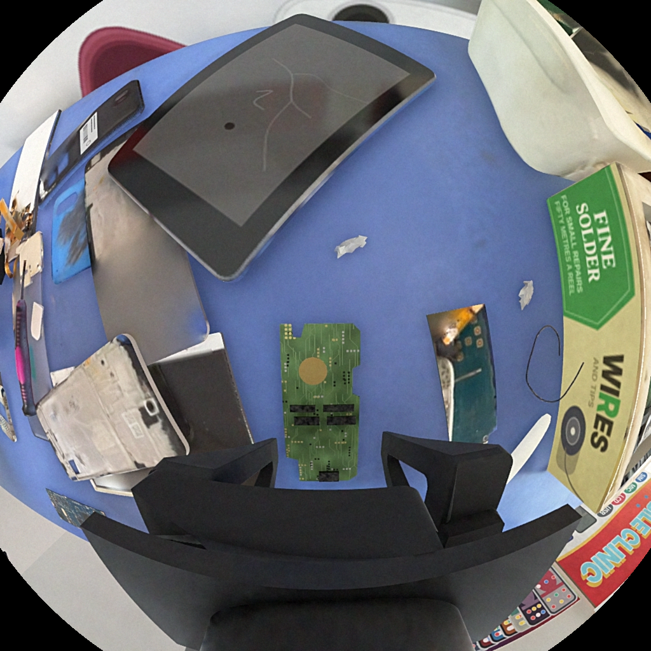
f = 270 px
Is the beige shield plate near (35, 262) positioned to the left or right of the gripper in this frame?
left
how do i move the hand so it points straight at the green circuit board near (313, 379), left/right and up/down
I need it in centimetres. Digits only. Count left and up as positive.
[+0.8, +3.4]
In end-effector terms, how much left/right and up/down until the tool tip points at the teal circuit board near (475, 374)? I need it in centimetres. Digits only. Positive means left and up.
[-8.7, +3.3]
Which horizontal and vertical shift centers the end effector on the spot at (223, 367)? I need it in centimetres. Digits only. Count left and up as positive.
[+5.7, +4.0]
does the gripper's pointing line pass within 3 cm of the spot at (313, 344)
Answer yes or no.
no
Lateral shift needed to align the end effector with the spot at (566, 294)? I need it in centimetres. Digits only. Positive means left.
-16.7
